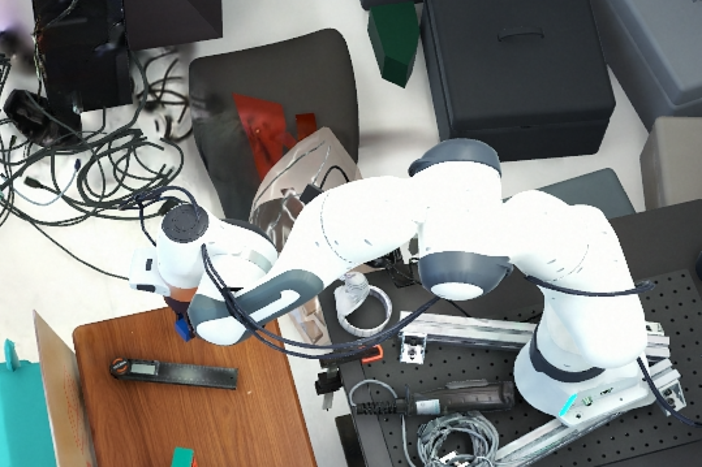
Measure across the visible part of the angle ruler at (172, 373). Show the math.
Actual span ≈ 21.5 cm
Edge pixels: (109, 367), (236, 379)
Apparent span = √((236 - 109)² + (379 - 367)²) = 128 px
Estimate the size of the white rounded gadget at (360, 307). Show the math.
Actual span ≈ 10.4 cm
Edge pixels: (337, 288), (384, 326)
Apparent span = √((384 - 337)² + (326 - 288)²) = 60 px
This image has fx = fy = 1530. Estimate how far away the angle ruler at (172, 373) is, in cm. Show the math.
Distance = focal length · actual span / apparent span = 1530 · 21.5 / 128 = 257.0 cm
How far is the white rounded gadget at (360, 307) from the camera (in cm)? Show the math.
Distance = focal length · actual span / apparent span = 1530 · 10.4 / 60 = 265.2 cm
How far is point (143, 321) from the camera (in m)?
2.643
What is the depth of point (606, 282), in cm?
214.0
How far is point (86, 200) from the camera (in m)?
3.602
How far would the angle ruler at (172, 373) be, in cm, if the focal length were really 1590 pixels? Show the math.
Distance = focal length · actual span / apparent span = 1590 · 21.5 / 128 = 267.1 cm
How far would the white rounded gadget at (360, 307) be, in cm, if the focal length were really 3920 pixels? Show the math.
Distance = focal length · actual span / apparent span = 3920 · 10.4 / 60 = 679.5 cm
